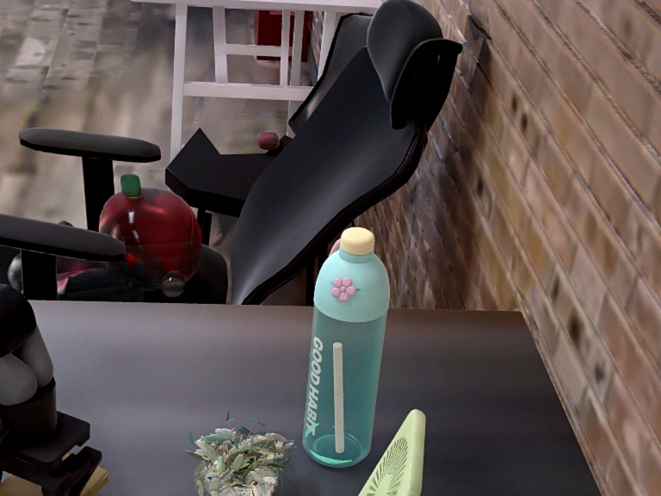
(1) Let me know the depth of the small potted plant at (x=235, y=461).
Solution: 3.9 ft.
(2) If I drew a straight line from the small potted plant at (x=235, y=461) to the surface at (x=603, y=342), how long would it be?
Solution: 1.5 ft.
(3) what is distance of the cream cylindrical cap at (x=362, y=236) to the camera
Solution: 3.9 ft.
(4) What's the distance from my viewpoint to the office chair at (x=316, y=199)?
Solution: 6.6 ft.
(5) Who's farther from the camera here, the surface at (x=194, y=168) or the light green desk fan at (x=393, y=476)?
Solution: The surface at (x=194, y=168).
(6) what is distance between the office chair at (x=316, y=199) and the surface at (x=339, y=137)
Solution: 0.5 ft.
(7) Compare the surface at (x=220, y=161) with the teal water bottle at (x=330, y=408): which one is closer to the camera?
Solution: The teal water bottle at (x=330, y=408).
(8) Determine whether the surface at (x=339, y=137) is located at a distance greater than 9 ft from the camera. True or false?
Solution: False.
